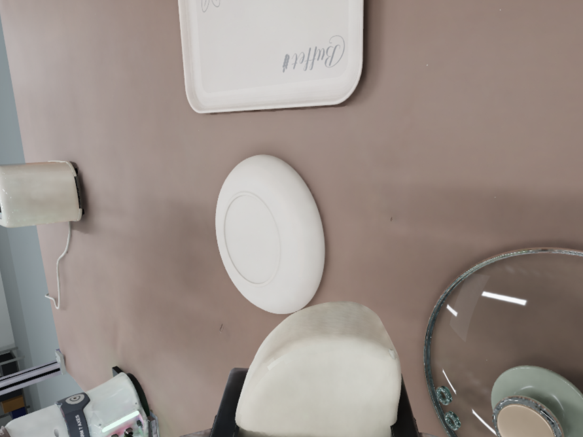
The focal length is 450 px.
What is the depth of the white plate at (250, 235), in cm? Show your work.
Actual size ≈ 18.9 cm
Edges: (250, 157), (289, 313)
Apparent size = √((289 − 250)² + (313 − 157)²) = 161 px
Depth = focal length × actual size / apparent size = 450 × 18.9 / 161 = 52.8 cm
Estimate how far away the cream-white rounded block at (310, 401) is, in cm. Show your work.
Actual size ≈ 4.0 cm
Edges: (238, 401), (399, 401)
Apparent size = 399 − 238 = 161 px
Depth = focal length × actual size / apparent size = 450 × 4.0 / 161 = 11.2 cm
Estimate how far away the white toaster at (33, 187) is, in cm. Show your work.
Actual size ≈ 13.4 cm
Edges: (31, 162), (36, 224)
Apparent size = √((36 − 31)² + (224 − 162)²) = 62 px
Depth = focal length × actual size / apparent size = 450 × 13.4 / 62 = 97.3 cm
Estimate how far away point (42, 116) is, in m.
1.131
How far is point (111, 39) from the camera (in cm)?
76.5
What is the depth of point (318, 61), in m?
0.439
